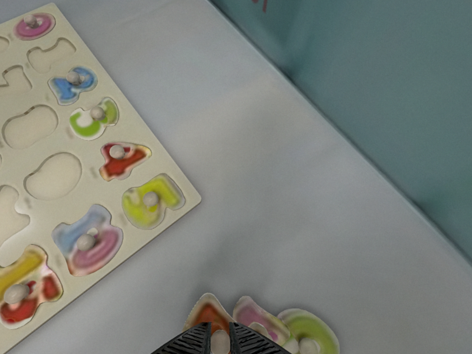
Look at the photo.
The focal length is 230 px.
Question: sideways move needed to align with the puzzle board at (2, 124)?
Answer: left by 20 cm

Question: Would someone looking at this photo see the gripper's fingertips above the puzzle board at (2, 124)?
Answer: no

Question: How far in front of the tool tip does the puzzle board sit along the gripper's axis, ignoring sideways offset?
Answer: 7 cm

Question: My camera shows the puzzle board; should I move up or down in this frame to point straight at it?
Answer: up

